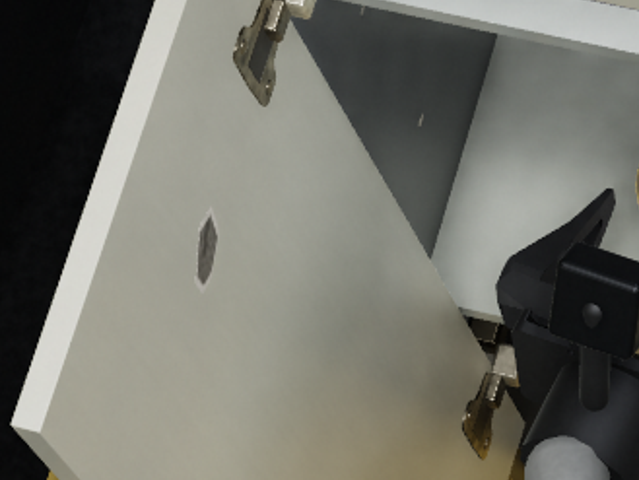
How much distance separates the camera from the spot at (x=346, y=41), in metres? Roughly is fine.
Answer: I'd say 2.4 m.
How far off is the spot at (x=616, y=14) from whoever took this picture, in metres? Roughly is fine.
Answer: About 2.2 m.
How far into the scene is the spot at (x=575, y=177), counting from the camera, in metres? Roughly is fine.
Answer: About 2.7 m from the camera.
How far away does the spot at (x=319, y=321) sit from the point where this was shot, in metres? Roughly is fine.
Answer: Looks like 2.4 m.
